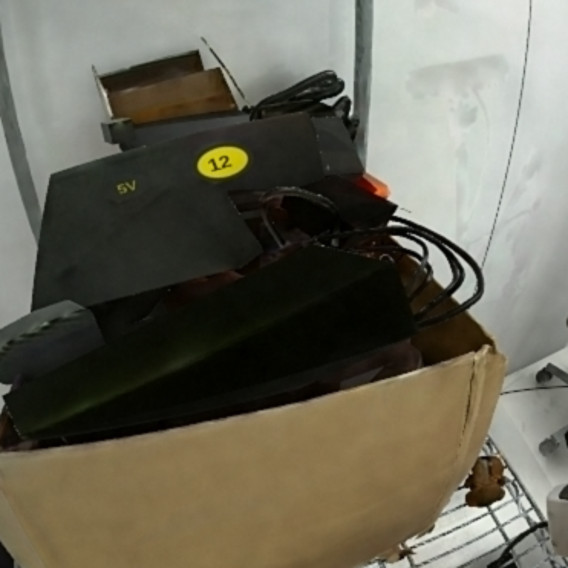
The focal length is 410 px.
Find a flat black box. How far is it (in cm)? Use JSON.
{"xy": [121, 210], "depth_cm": 29.2}
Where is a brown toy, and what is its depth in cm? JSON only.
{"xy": [484, 487], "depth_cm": 33.0}
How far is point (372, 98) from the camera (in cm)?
62.2
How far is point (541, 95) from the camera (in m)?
0.694
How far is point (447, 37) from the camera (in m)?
0.581
